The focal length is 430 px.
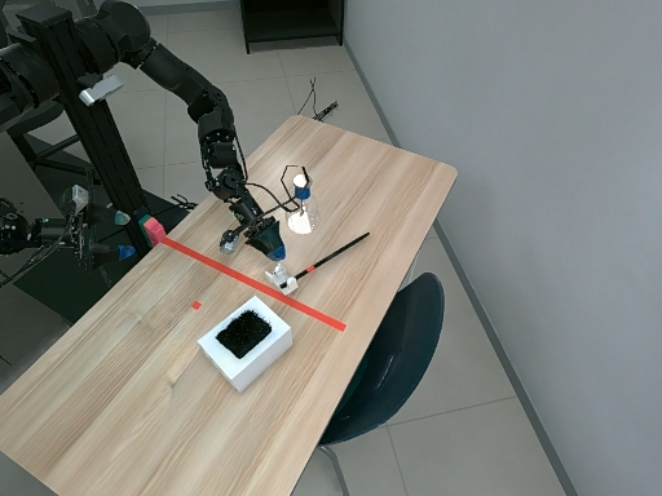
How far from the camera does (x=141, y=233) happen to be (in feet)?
3.735

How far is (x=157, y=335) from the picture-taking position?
957 millimetres

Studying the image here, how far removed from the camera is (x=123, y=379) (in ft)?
2.928

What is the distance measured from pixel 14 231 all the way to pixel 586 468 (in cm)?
160.0

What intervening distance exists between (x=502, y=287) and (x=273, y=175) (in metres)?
0.952

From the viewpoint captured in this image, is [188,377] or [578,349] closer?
[188,377]

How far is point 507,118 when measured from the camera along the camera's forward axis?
4.660 ft

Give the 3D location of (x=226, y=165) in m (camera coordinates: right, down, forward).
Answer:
(-0.230, -0.181, 0.951)

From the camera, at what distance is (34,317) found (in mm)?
1597

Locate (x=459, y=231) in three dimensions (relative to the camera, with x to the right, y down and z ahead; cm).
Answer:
(56.5, -7.1, 189.3)

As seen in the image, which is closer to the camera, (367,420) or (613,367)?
(367,420)

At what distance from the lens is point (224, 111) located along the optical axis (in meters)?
0.976

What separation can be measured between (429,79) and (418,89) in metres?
0.146

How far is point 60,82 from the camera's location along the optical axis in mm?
811

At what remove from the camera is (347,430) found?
33.18 inches

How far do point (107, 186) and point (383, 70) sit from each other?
195.1cm

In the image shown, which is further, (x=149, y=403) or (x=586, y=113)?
(x=586, y=113)
